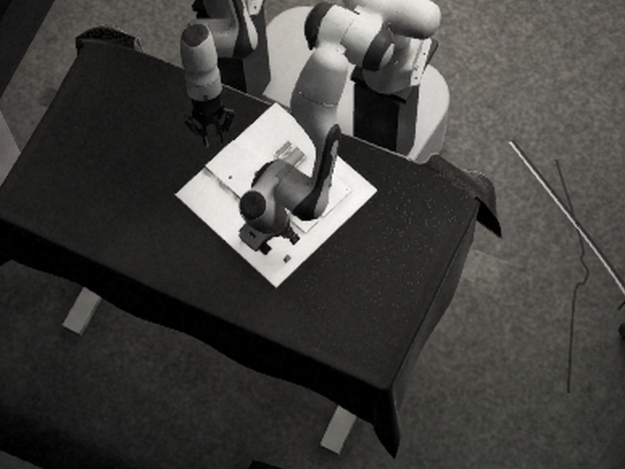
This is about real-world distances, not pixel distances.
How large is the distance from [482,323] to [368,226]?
87.5 cm

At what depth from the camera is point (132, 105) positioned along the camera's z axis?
4.038 meters

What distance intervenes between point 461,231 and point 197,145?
752 millimetres

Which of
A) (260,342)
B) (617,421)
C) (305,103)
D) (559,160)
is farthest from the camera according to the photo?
(559,160)

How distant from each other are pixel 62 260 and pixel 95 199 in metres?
0.204

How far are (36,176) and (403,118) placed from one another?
104.3 centimetres

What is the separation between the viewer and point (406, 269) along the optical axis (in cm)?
383.1

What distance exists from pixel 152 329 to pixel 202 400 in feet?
0.938

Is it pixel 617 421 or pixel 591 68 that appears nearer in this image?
pixel 617 421

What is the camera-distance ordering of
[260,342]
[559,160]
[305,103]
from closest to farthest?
[305,103] < [260,342] < [559,160]

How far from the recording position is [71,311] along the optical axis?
4.621 metres

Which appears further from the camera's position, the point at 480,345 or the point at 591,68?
the point at 591,68

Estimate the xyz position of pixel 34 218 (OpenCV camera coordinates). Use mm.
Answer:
(-747, -43, 3914)

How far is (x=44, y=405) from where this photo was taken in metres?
4.536

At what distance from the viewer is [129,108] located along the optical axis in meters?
4.034

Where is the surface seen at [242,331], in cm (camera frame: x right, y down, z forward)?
(-18.2, 25.1, 379.4)

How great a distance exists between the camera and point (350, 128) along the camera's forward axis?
4550 mm

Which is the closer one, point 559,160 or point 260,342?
point 260,342

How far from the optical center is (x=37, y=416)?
4.522 m

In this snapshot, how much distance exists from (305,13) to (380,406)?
1491 millimetres

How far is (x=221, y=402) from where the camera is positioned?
4527 mm

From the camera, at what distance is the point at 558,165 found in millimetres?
4801

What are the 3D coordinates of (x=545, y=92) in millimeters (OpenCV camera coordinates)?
(774, -472, 4912)
